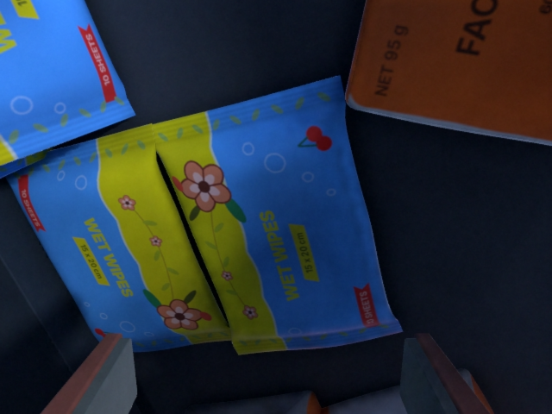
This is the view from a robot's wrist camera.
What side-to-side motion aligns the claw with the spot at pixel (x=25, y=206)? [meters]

0.122 to the left

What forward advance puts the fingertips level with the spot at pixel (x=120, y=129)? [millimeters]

74

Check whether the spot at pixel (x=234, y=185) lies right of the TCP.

no

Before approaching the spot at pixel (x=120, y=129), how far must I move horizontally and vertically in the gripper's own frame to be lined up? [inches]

2.7 to the left, then 2.4 up

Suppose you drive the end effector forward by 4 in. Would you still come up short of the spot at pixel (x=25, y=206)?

no

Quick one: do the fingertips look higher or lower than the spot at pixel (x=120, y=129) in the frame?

lower

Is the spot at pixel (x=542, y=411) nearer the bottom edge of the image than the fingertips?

yes

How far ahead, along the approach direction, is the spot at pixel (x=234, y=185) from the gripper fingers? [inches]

2.0

